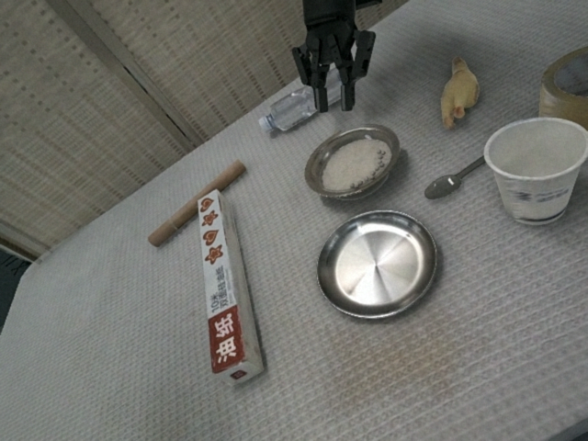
Query: Depth estimate for the steel plate at column 396, row 255, please. Give it in mm. Just the number.
Result: 380
Query: How far apart are the point at column 180, row 429 and the white paper cup at column 535, row 163 in real space, point to point? Give it in mm. Just the number.
Result: 485
Query: From this vantage point, how far off is the white paper cup at column 535, row 163? Give it in mm. Just the number.
Result: 336
